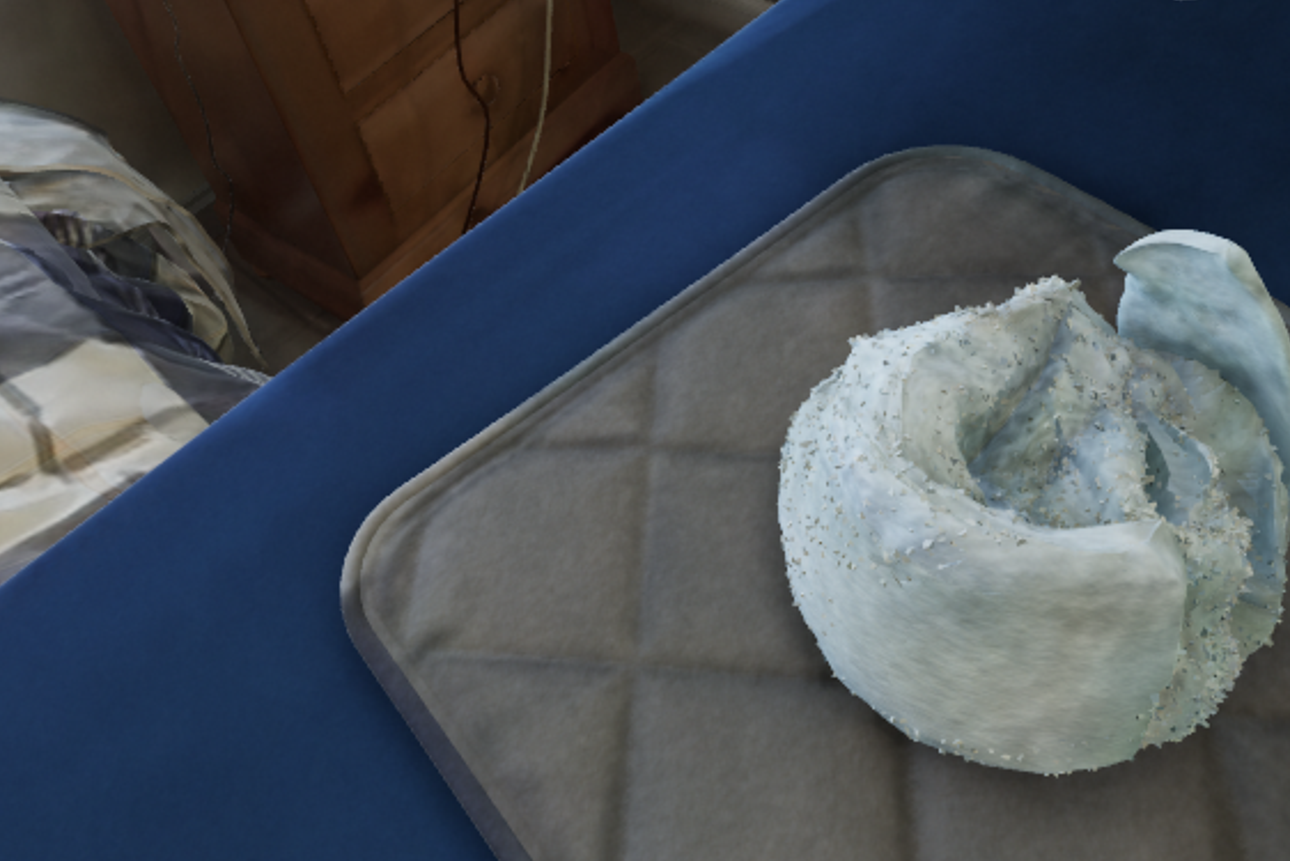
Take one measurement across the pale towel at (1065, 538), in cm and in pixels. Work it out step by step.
True size ≈ 7.3 cm
Edges: (986, 307), (1138, 750)
Size in pixels = √((1138 − 986)² + (750 − 307)²) = 468 px
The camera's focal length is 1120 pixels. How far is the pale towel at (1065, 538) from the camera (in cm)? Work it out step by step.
Distance = focal length × true size ÷ size in pixels = 1120 × 7.3 ÷ 468 = 17.5 cm
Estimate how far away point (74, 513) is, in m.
0.565
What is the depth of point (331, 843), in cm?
23.4
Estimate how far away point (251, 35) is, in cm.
119.1
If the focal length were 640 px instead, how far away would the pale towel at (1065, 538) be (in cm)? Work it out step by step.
Distance = focal length × true size ÷ size in pixels = 640 × 7.3 ÷ 468 = 10.0 cm
